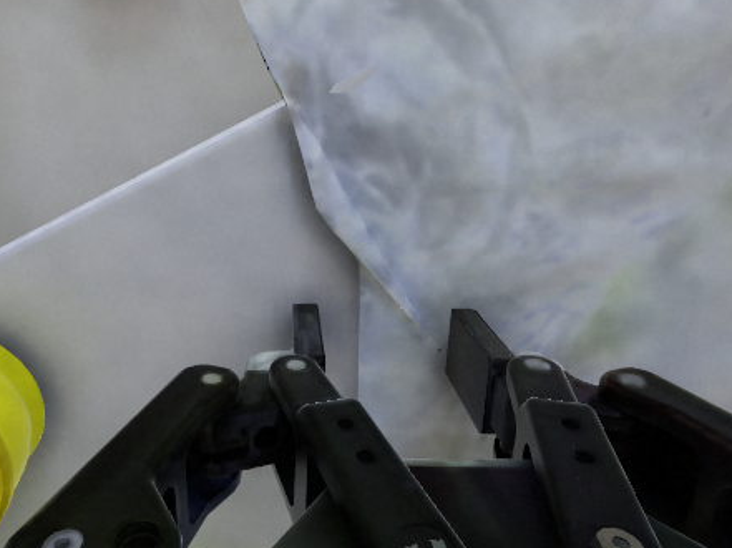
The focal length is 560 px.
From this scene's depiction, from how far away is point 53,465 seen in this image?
0.570 ft

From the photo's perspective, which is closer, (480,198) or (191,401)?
(191,401)

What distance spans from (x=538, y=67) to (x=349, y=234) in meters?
0.063

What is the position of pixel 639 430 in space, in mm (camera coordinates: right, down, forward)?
(56, 33, 127)

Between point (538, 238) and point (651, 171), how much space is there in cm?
3.4

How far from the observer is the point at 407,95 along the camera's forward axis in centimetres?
15.1

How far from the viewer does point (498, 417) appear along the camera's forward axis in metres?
0.139

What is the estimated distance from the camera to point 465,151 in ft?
0.505

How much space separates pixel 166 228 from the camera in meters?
0.155

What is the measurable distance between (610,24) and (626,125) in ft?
0.088

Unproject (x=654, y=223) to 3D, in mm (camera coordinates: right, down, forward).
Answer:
(80, -15, 172)

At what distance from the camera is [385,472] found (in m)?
0.086

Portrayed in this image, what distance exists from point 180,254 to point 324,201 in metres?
0.046

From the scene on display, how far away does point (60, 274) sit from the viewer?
15.4 cm

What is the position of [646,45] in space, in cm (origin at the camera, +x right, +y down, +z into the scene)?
(6.7, -5.6, 14.7)

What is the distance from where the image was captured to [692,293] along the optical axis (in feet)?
0.593

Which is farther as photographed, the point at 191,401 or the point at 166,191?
the point at 166,191

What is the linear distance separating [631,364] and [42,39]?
1.152 feet

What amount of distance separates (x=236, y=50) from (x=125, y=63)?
7.0 cm

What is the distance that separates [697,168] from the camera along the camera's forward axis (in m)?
0.168
